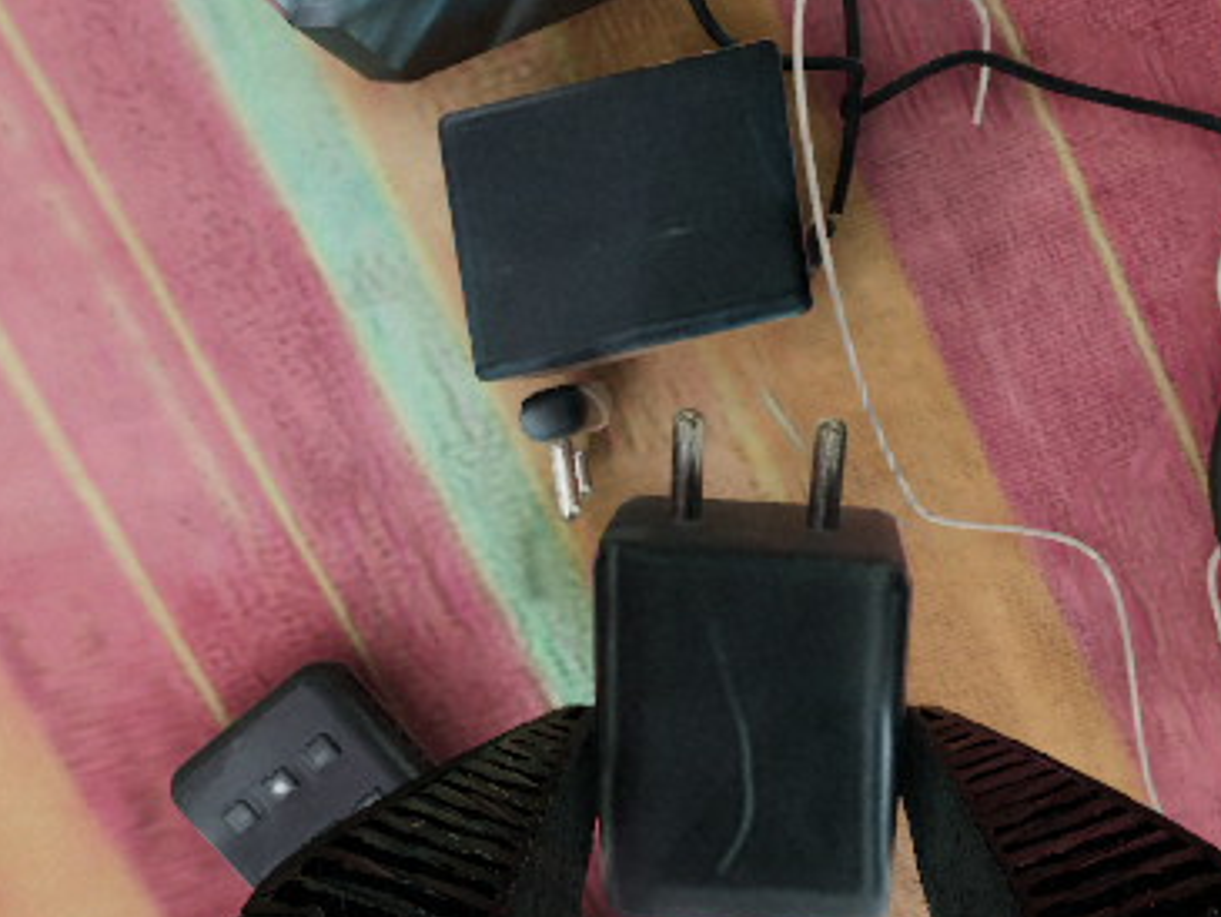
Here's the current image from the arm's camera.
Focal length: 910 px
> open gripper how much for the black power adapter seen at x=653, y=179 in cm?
5.9
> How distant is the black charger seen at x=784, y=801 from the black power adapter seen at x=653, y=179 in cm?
10.0
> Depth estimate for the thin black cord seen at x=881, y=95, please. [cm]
18.6
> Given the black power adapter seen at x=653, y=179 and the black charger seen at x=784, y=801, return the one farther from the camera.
black power adapter
